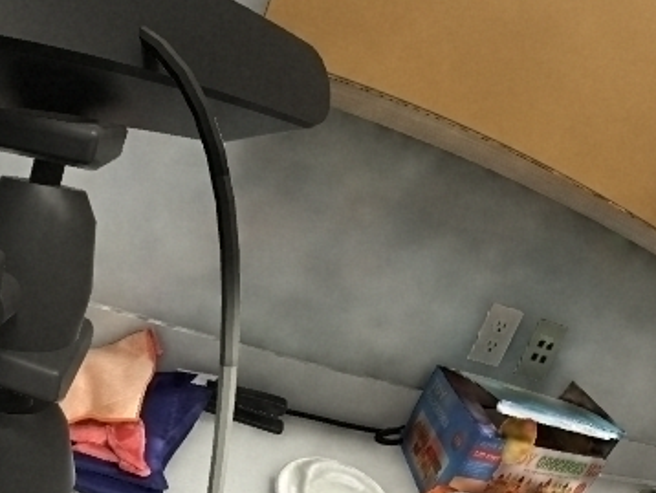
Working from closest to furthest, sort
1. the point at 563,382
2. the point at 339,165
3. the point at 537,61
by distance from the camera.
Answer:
1. the point at 537,61
2. the point at 339,165
3. the point at 563,382

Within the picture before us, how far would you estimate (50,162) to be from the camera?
8.9 centimetres

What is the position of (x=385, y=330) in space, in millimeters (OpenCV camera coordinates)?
(96, 137, 818)

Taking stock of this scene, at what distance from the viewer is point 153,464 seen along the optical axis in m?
0.537

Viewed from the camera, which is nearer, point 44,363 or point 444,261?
point 44,363

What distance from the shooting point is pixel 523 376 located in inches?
34.45

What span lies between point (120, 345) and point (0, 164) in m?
0.347

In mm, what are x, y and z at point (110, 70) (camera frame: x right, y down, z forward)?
(-38, -33, 82)

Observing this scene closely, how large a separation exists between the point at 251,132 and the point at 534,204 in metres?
0.742

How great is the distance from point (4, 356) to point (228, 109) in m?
0.076

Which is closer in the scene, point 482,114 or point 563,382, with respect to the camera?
point 482,114

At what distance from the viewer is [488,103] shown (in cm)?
39.2

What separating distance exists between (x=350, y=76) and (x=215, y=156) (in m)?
0.310

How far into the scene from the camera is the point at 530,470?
67.4cm

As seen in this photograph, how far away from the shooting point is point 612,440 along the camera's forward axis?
0.716m

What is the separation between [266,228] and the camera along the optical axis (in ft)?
2.454

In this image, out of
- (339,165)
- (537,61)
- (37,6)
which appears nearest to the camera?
(37,6)

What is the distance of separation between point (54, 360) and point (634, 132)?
0.496 metres

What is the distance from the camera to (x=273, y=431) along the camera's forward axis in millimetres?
748

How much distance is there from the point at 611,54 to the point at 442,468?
596 millimetres

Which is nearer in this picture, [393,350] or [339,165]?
[339,165]

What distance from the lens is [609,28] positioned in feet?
1.269

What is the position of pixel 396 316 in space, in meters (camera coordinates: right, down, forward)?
(0.113, 0.112, 0.814)
